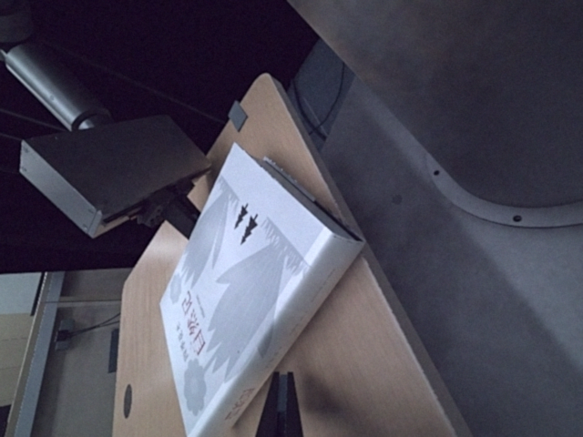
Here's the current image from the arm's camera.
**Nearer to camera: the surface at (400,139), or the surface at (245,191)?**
the surface at (245,191)

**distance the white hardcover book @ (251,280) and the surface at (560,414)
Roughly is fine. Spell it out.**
twenty-seven centimetres

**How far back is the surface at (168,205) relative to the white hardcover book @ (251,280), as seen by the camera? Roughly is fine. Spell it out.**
ten centimetres

